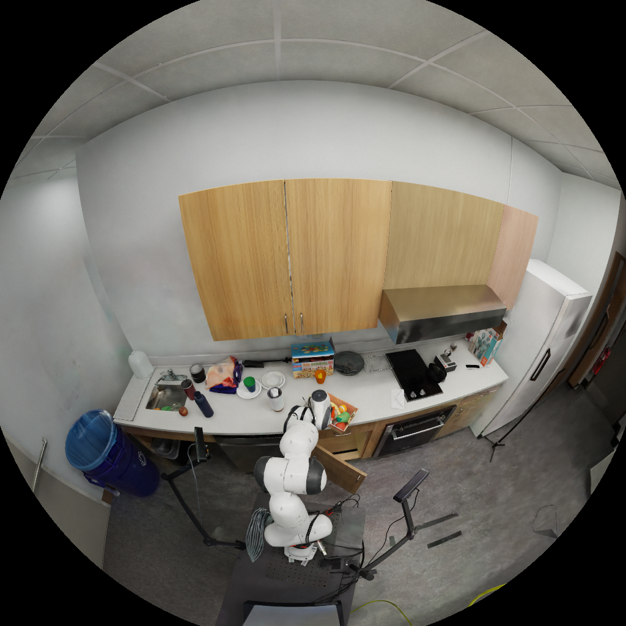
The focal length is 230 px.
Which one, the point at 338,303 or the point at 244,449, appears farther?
the point at 244,449

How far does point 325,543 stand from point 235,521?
109.8 cm

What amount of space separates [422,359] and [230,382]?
146.4 centimetres

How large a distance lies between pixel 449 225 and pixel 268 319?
103.5 cm

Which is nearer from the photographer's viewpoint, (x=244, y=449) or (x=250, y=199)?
(x=250, y=199)

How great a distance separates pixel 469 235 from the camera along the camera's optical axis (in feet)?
3.235

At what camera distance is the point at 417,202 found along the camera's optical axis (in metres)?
0.881

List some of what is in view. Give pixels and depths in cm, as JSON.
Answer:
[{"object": "play food set box", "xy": [304, 351], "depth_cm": 151.7}, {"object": "cabinet door", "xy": [238, 259], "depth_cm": 94.6}, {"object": "fridge door", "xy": [547, 364], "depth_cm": 118.0}, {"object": "blue bin", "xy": [115, 466], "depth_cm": 93.3}]

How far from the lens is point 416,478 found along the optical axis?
635 millimetres

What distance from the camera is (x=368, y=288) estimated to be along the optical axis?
1097mm

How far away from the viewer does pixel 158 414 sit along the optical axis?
1246 mm

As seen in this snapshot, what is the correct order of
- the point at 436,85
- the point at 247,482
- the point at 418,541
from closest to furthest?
the point at 436,85, the point at 418,541, the point at 247,482

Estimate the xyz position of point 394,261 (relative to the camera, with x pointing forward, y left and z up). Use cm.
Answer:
(103.2, -39.0, 24.4)

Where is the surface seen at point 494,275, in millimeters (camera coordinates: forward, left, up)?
(1144, -1170, 243)

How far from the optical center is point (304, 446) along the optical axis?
59.9 cm

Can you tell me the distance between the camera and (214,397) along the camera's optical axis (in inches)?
55.80

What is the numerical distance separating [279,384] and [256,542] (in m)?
1.039

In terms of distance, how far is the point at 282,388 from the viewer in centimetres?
150.4
